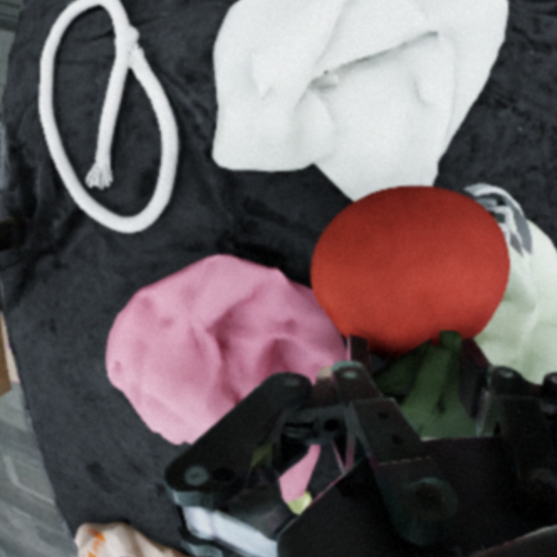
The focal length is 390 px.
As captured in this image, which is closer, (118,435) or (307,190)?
(307,190)

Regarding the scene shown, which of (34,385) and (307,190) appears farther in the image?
(34,385)

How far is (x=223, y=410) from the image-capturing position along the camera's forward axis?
0.266m

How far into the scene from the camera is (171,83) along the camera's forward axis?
28.6 cm

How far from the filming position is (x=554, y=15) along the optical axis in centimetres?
22.6

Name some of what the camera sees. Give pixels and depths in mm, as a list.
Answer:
- white rope (140, 66): 277 mm
- white cloth (322, 49): 214 mm

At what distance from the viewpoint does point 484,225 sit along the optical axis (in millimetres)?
128

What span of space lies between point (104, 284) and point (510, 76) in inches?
15.38

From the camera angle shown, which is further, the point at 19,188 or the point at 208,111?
the point at 19,188

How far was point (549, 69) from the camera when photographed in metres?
0.240

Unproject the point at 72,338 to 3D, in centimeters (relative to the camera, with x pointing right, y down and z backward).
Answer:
(-20.6, 5.9, -35.5)

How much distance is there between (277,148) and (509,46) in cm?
21.1

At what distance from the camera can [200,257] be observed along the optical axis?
0.318 metres

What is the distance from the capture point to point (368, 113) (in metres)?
0.268

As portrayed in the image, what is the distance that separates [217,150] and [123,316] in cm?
15.8

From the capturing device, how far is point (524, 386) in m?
0.103

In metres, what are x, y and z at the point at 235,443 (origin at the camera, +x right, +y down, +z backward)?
(-0.011, 0.040, -0.090)

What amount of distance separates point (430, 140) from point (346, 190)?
73 mm
